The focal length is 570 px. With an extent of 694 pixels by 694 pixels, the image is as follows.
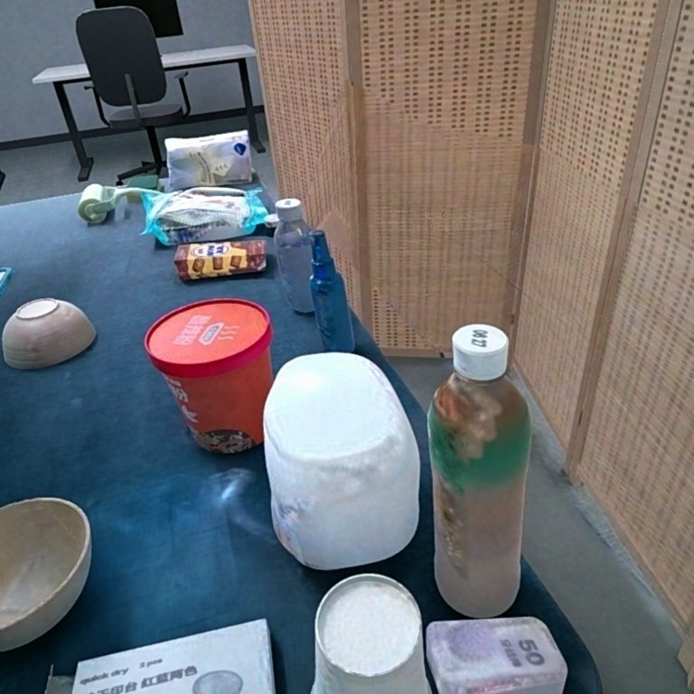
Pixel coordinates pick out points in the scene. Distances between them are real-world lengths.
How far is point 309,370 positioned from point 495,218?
132.7cm

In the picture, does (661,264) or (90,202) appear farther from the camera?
(90,202)

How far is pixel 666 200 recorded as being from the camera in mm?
988

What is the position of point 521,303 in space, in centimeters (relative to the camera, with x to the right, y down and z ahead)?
(53.1, -13.3, 172.7)

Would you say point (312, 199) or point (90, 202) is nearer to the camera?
point (90, 202)

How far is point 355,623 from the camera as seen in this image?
293mm

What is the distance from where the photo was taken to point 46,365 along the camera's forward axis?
0.726 meters

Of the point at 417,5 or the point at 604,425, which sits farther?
the point at 417,5

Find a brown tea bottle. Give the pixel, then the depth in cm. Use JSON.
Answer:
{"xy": [490, 450], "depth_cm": 31.5}

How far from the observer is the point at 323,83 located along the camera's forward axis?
63.35 inches

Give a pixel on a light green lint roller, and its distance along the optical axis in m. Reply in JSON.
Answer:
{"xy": [98, 207], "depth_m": 1.154}

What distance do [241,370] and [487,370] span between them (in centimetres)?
26.8

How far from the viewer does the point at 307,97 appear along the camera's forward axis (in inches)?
67.22

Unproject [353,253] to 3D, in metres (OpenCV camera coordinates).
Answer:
(0.021, -0.297, 1.802)

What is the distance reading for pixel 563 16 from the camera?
4.252ft

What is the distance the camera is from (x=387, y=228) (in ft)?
5.606

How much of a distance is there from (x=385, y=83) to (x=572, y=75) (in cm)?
46.6

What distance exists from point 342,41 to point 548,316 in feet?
2.963

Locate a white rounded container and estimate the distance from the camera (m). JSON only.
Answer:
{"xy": [344, 403], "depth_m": 0.418}

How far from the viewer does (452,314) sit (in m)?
1.833
